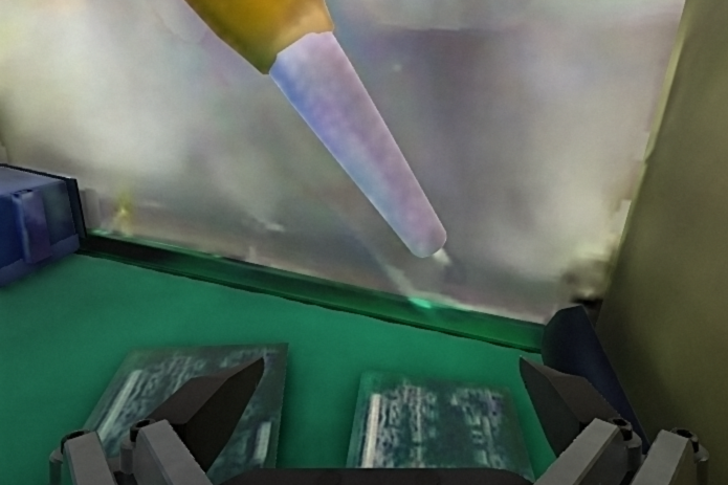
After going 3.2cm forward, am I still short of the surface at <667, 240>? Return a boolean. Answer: true
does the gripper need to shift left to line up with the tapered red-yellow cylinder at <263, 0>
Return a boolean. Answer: true
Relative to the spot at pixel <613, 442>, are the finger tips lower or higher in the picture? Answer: higher
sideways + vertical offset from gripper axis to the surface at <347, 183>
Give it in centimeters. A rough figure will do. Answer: left by 4cm; up by 8cm
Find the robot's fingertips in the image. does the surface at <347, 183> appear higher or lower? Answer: higher
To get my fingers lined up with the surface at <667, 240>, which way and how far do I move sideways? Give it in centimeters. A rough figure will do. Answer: right by 18cm
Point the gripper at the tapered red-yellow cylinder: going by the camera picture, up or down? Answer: up
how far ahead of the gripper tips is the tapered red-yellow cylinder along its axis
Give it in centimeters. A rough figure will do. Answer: 1cm
